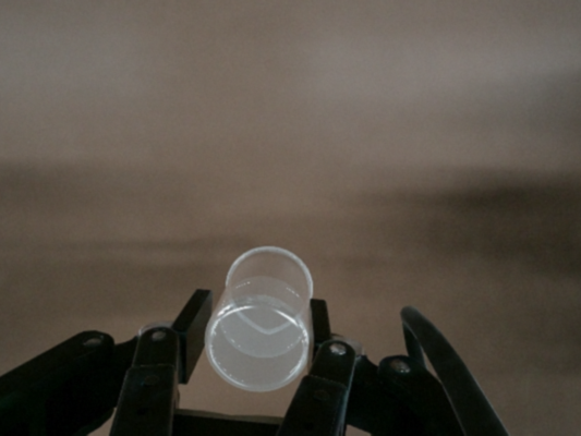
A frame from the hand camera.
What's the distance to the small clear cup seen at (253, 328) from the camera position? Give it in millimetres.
139 millimetres
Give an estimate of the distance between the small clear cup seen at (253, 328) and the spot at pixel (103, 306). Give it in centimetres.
16.7 centimetres
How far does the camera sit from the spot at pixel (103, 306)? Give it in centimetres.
25.3 centimetres
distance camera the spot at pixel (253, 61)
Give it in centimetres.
22.1 centimetres
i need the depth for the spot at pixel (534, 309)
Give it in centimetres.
28.7 centimetres
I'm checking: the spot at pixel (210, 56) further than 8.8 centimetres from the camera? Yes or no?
Yes
